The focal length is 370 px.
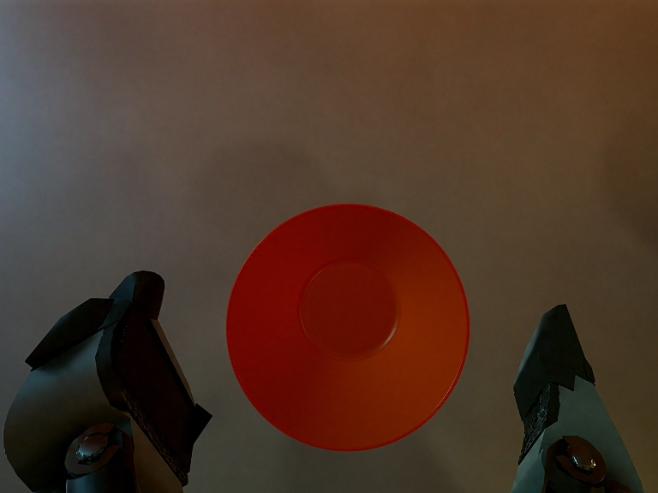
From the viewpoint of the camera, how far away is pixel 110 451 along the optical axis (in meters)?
0.068

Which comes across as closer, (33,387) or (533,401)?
(33,387)

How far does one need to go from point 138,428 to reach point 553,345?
0.104 meters

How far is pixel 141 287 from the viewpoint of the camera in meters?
0.091

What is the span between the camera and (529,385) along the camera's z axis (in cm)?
9.9

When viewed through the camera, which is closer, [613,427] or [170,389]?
[613,427]

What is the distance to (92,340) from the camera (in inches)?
3.19

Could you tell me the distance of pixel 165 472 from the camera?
0.091 m

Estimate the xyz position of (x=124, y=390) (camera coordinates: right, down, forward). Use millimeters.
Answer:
(-43, 31, 81)

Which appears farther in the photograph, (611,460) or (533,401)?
(533,401)

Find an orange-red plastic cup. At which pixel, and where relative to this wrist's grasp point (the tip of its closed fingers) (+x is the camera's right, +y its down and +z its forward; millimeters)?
(385, 357), offset (19, 38, 56)

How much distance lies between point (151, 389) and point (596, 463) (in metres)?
0.099

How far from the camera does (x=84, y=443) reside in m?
0.068

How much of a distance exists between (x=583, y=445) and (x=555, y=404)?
0.017 m

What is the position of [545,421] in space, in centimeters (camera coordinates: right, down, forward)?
(5.0, 4.1, 8.3)

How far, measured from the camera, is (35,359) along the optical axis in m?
0.074

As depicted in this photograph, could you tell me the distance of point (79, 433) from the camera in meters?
0.075

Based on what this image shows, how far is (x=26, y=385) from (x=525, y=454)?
0.111 meters
